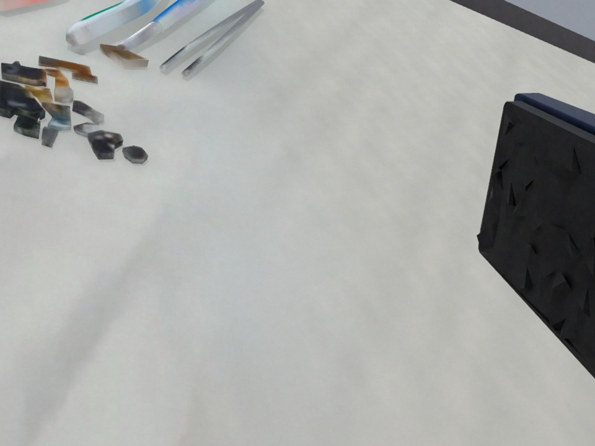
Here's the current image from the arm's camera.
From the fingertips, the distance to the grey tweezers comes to 312 mm.
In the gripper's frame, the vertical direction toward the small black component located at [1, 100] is down.
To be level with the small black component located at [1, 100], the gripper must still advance 165 mm.
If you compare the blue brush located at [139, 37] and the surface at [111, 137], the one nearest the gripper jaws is the surface at [111, 137].
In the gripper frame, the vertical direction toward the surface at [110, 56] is down.
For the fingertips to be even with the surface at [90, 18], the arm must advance 229 mm.
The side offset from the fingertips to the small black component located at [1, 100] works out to 88 mm to the left.
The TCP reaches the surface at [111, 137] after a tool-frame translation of 42 mm to the left, 40 mm down and 162 mm forward.
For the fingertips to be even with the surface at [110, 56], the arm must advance 222 mm.
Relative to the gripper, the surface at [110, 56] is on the left.
